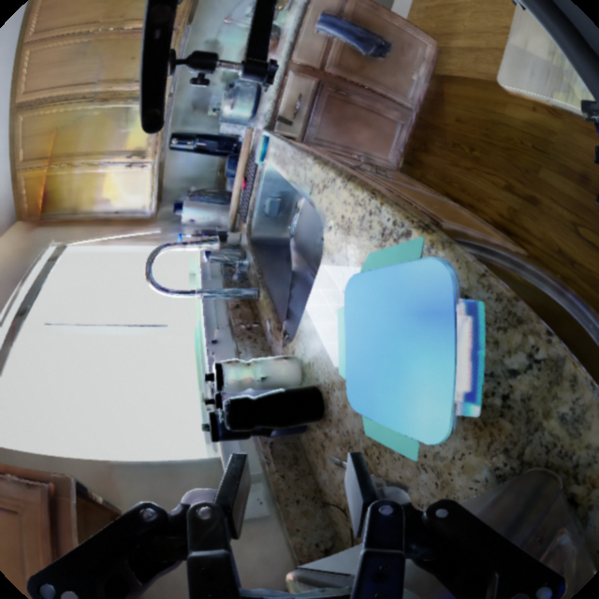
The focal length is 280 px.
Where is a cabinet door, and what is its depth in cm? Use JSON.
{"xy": [105, 61], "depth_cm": 79.4}
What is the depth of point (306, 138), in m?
1.19
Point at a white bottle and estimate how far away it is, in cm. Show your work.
Location: (275, 376)
Edge pixels: (223, 376), (301, 369)
Apparent span = √((301 - 223)² + (376 - 369)²) = 78 px
Actual span ≈ 18.7 cm
Depth = focal length · actual span / apparent span = 280 · 18.7 / 78 = 67.1 cm
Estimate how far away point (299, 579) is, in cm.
17.7
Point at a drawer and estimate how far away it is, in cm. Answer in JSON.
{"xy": [287, 118], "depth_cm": 110.2}
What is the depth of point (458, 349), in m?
0.20
